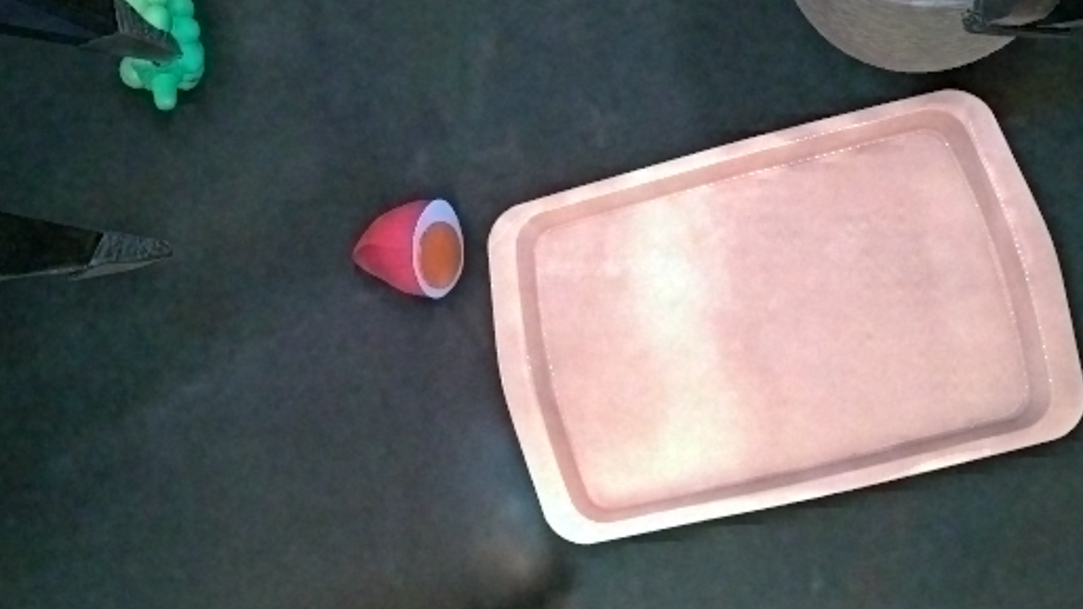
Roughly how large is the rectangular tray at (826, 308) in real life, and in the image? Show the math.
Actual size ≈ 22.8 cm
Opposite edges: (504, 388), (1055, 250)
Size in pixels = sqrt((1055 - 504)^2 + (388 - 250)^2) = 568 px
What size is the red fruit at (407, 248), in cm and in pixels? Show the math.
Actual size ≈ 4.7 cm
Opposite edges: (356, 248), (463, 248)
Size in pixels = 463 - 356 = 107 px
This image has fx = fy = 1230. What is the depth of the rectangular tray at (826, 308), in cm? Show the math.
Depth = focal length * actual size / size in pixels = 1230 * 22.8 / 568 = 49.4 cm
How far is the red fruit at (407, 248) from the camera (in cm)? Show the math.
Depth = focal length * actual size / size in pixels = 1230 * 4.7 / 107 = 54.0 cm
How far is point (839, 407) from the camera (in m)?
0.495
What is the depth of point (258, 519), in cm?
53.6
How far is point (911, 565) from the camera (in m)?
0.478
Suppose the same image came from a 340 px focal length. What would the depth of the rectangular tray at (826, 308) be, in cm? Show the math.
Depth = focal length * actual size / size in pixels = 340 * 22.8 / 568 = 13.6 cm
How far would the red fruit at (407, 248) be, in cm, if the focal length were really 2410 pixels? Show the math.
Depth = focal length * actual size / size in pixels = 2410 * 4.7 / 107 = 105.9 cm
